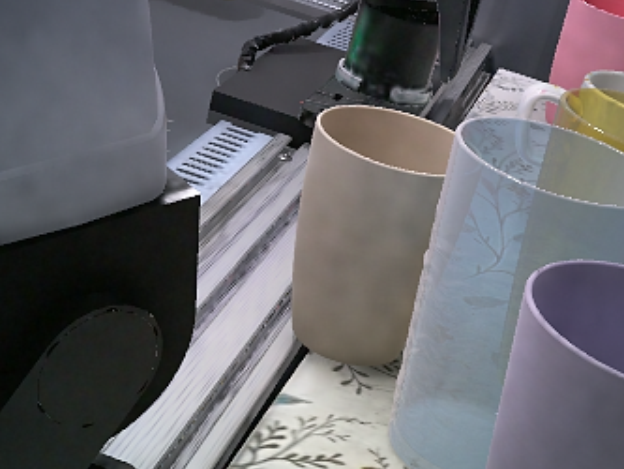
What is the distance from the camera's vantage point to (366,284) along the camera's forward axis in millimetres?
569

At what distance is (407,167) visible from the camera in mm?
620

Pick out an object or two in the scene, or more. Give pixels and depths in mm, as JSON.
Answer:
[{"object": "purple cup", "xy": [589, 404], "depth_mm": 378}]

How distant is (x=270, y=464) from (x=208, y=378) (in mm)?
63

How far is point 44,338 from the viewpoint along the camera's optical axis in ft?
0.973

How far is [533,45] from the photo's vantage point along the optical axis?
1193mm

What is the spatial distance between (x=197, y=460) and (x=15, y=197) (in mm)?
246

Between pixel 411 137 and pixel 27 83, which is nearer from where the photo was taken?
pixel 27 83

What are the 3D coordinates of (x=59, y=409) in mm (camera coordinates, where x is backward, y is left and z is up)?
(-306, 60, -41)

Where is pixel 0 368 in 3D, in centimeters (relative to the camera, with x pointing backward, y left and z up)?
(-29.8, 7.1, -3.1)

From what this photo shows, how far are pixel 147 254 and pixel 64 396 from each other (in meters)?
0.038

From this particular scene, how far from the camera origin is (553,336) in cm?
38.3

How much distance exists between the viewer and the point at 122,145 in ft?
0.960

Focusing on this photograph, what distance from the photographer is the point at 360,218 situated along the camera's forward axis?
0.555m

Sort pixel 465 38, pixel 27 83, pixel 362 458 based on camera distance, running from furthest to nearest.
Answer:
pixel 362 458 → pixel 465 38 → pixel 27 83

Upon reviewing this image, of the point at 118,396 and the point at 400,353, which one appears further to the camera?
the point at 400,353

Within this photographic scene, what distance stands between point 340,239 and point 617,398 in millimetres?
211

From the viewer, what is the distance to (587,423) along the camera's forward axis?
380 millimetres
